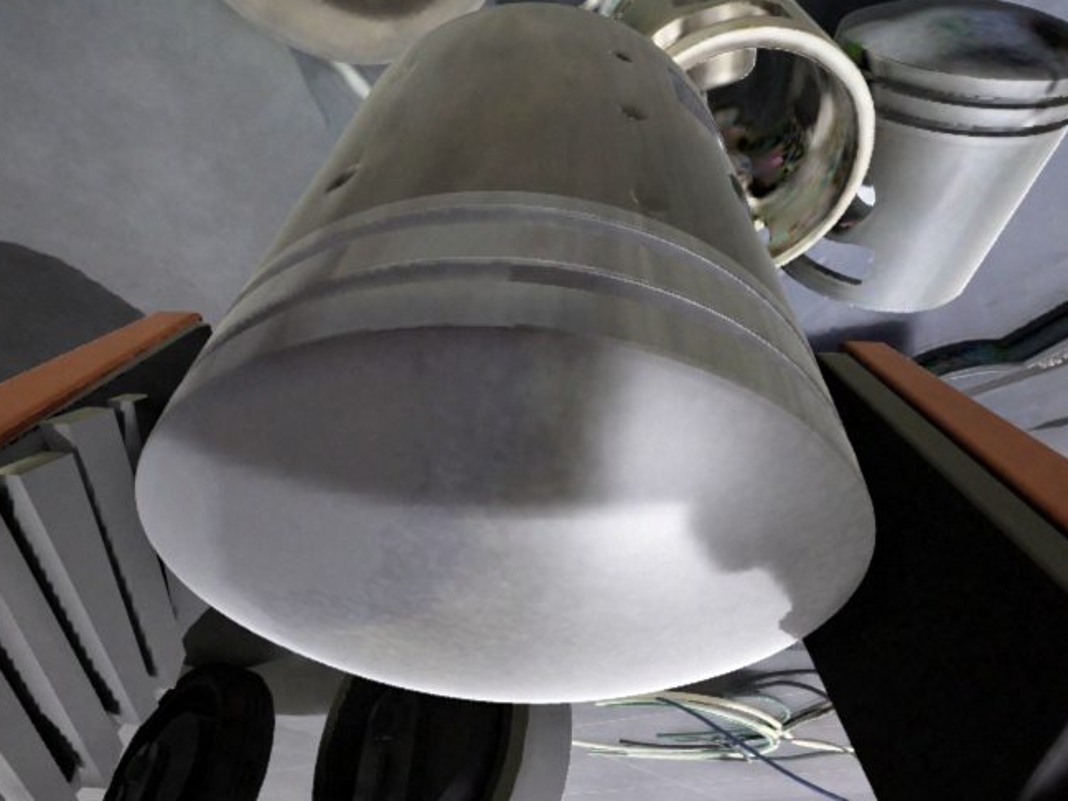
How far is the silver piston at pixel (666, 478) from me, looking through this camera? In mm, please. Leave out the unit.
33
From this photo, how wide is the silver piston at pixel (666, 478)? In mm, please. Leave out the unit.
50
